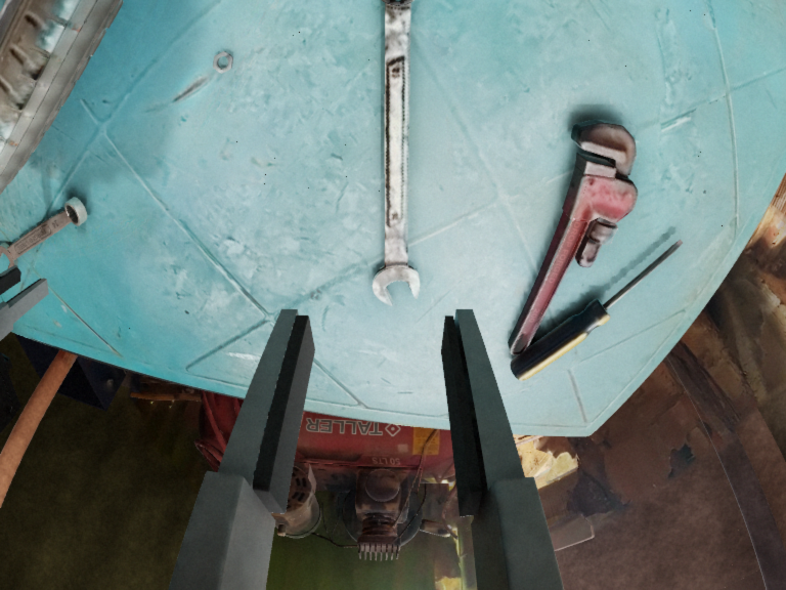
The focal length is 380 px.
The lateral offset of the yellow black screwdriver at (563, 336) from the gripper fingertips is 13.2cm right.
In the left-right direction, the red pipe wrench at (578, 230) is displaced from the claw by 12.0cm right.
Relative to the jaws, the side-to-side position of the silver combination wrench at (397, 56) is 0.6cm right.
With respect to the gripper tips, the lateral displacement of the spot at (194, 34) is 10.6cm left.
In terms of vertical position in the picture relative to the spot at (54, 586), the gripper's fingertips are further up.
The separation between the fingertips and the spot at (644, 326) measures 29.5cm.
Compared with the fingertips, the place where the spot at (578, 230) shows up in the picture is higher.
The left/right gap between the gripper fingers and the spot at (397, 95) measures 0.6cm right.
